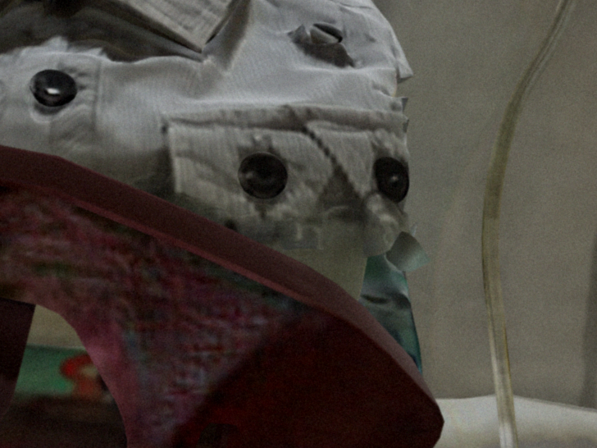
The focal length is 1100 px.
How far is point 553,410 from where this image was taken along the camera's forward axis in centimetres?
56.2

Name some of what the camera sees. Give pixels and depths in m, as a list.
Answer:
- cream iron cord [494, 204]: 0.478 m

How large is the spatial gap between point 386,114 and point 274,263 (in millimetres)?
184

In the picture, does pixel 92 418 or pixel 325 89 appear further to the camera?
pixel 325 89

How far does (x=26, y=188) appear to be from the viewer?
0.130 m

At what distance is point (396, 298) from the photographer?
0.365m

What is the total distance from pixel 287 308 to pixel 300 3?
0.885 feet

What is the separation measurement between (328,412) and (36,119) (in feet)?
0.600

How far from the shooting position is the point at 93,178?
14.3 centimetres

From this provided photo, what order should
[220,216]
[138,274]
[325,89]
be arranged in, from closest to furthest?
[138,274] → [220,216] → [325,89]

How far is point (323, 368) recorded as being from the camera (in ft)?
0.472

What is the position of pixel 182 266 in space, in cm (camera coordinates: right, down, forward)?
(-1.4, 0.5, 13.6)

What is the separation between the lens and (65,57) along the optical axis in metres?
0.322

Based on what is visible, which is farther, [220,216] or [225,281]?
[220,216]

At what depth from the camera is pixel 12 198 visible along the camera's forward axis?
0.428ft

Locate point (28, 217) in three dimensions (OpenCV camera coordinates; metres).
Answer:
(-0.033, -0.001, 0.131)

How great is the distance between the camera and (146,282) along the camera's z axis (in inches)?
5.37
